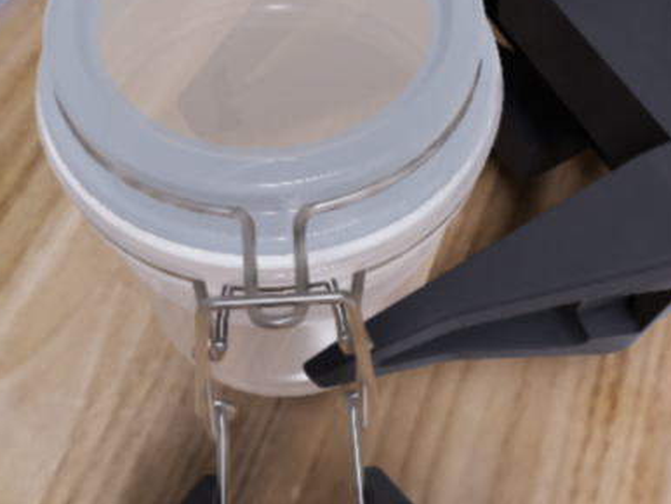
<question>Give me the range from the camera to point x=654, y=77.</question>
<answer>4.6 inches</answer>
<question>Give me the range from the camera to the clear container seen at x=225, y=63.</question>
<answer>3.8 inches</answer>
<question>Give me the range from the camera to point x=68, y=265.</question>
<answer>7.0 inches</answer>
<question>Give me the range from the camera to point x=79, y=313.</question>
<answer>6.8 inches</answer>
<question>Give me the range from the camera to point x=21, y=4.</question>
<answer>9.0 inches</answer>
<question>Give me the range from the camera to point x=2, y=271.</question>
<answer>7.0 inches</answer>
